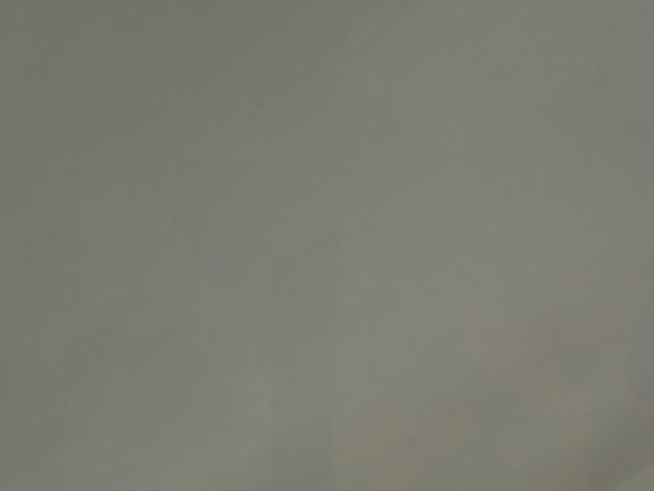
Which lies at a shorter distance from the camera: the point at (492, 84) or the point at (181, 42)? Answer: point at (181, 42)
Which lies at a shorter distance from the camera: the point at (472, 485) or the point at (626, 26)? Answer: point at (626, 26)
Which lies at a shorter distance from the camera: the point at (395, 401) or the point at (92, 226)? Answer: point at (92, 226)
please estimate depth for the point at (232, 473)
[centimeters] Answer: 101.6
